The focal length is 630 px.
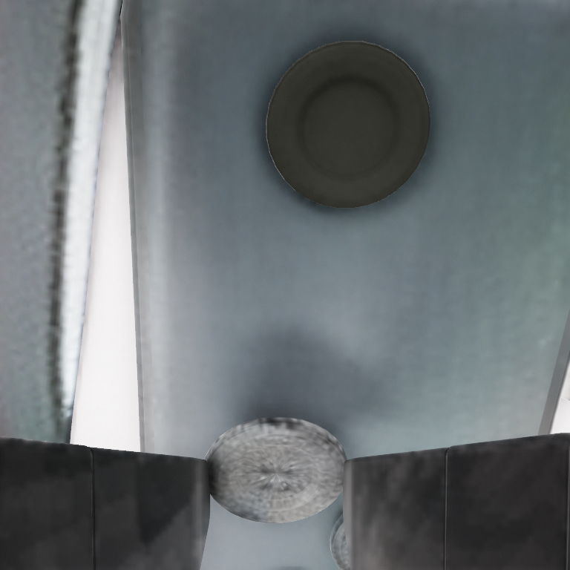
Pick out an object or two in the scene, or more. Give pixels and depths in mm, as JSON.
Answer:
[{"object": "grey button", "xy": [288, 477], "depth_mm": 109}, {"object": "black button", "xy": [323, 134], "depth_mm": 95}]

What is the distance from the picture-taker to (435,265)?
107 millimetres

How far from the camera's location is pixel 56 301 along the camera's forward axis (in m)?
0.12

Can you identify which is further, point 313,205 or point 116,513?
point 313,205

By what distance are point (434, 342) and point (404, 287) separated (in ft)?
0.04

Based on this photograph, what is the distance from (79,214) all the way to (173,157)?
0.02m

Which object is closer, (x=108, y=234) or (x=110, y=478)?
(x=110, y=478)

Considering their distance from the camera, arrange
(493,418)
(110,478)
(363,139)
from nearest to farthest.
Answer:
(110,478) → (363,139) → (493,418)

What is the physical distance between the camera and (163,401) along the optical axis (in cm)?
11.8

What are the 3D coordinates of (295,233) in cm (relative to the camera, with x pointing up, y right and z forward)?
(0.9, 0.2, 10.5)

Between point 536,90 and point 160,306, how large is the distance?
70 millimetres

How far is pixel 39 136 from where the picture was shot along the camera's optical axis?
10.2cm

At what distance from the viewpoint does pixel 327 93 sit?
0.09m

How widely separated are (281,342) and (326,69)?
0.05m

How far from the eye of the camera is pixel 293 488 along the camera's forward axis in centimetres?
11.0

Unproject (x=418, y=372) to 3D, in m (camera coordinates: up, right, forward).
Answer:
(-0.016, 0.025, 0.115)

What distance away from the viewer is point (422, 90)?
3.62 inches

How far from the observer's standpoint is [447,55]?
0.09 meters
